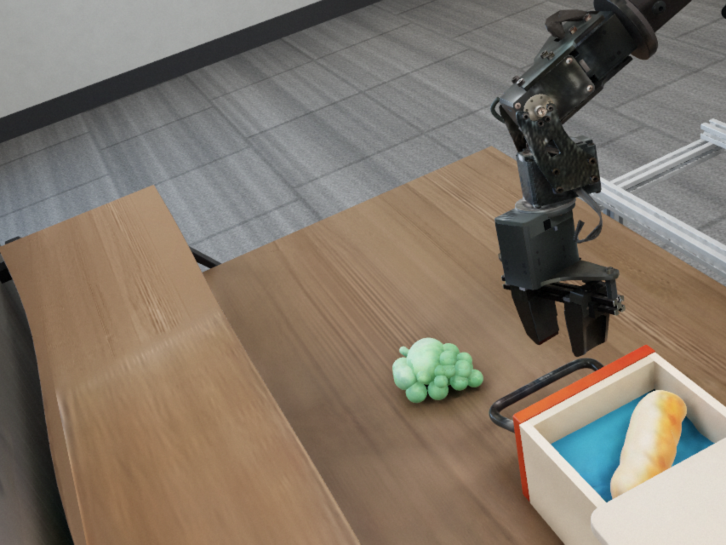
The estimated distance from point 501,378 to the green toy grapes at 413,372 is 7.9 cm.
Point 271,318 has a depth from the camera of 83.4 cm.
From where the picture was taken, the green toy grapes at 413,372 is about 68.7 cm away.
In this photo, of point 85,364 and point 81,249, the one closer to the camera is point 85,364.
Point 411,259 lies at roughly 86.8 cm from the camera.
Seen from the camera, of point 501,378 and point 667,421 the further one is point 501,378.
The camera sees point 396,224 at a depth of 93.1 cm.
Point 81,249 lies at a distance from point 411,259 of about 34.5 cm.
